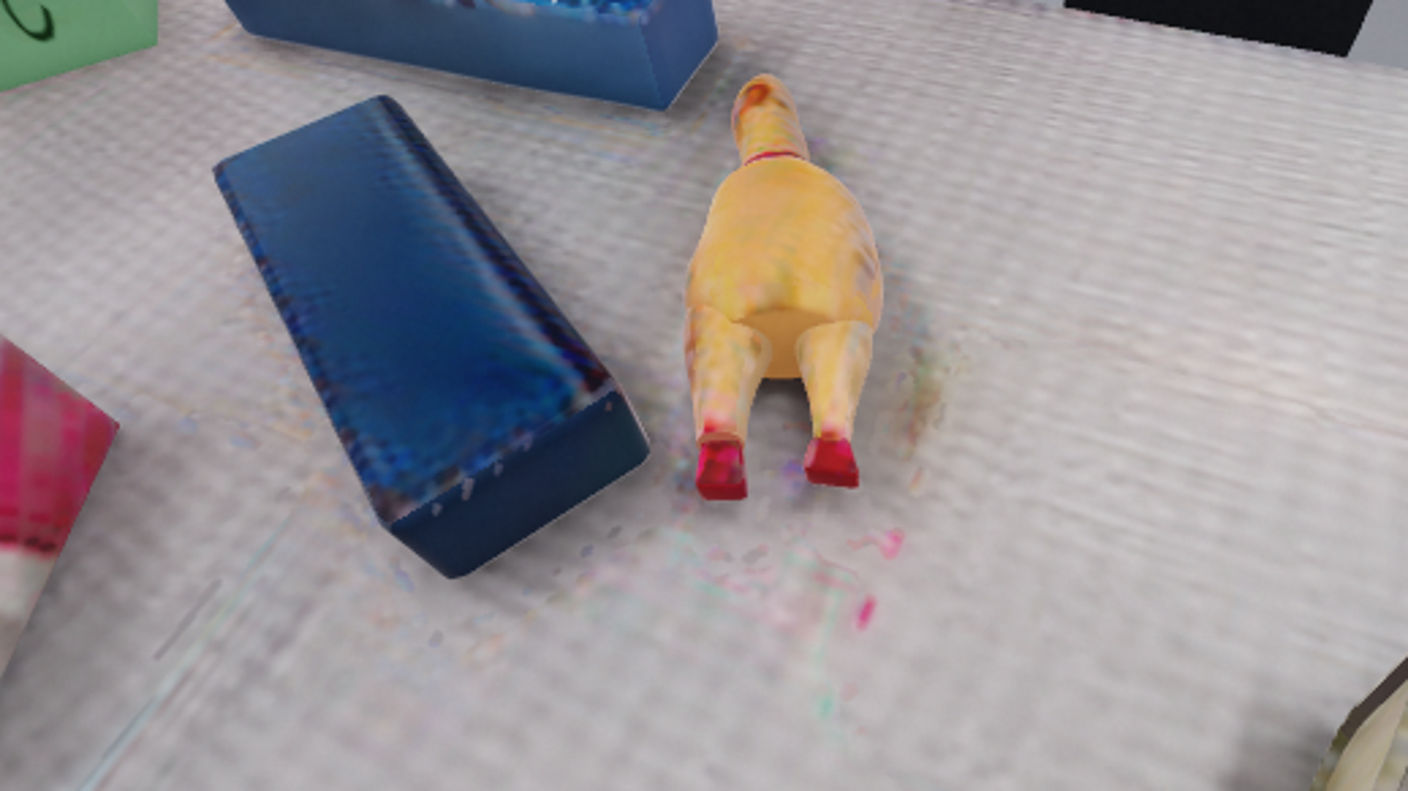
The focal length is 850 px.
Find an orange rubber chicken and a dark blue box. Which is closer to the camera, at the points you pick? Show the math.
Orange rubber chicken: at (816, 308), depth ≈ 20.9 cm
Dark blue box: at (482, 455), depth ≈ 18.8 cm
Compare the depths: 18.8 < 20.9
Closer to the camera: dark blue box
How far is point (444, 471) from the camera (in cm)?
18.6
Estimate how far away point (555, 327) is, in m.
0.21
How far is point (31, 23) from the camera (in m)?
0.35
